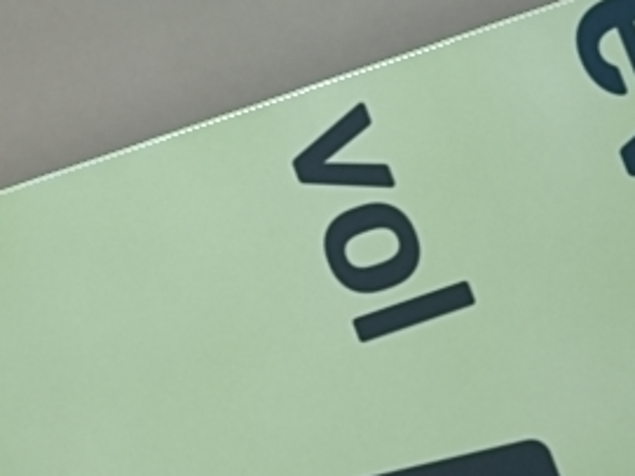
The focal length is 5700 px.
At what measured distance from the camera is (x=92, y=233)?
0.899 meters

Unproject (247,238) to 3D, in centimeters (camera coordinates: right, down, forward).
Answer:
(-1.1, 0.0, 90.0)

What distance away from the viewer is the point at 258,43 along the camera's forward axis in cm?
94.6

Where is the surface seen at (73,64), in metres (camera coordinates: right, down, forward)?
(-0.040, -0.029, 0.944)

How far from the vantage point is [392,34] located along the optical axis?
0.947 m

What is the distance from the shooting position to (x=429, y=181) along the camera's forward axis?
0.904 metres

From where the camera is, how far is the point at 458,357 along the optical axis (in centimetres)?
89.6

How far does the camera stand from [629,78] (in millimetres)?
909

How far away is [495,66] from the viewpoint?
0.909 metres

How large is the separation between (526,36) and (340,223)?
4.3cm

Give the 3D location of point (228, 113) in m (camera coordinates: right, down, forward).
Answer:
(-0.014, -0.020, 0.906)

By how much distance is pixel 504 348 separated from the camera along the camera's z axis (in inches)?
35.29

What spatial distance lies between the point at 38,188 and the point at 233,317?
0.037 metres

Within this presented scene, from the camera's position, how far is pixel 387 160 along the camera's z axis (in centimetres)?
90.4
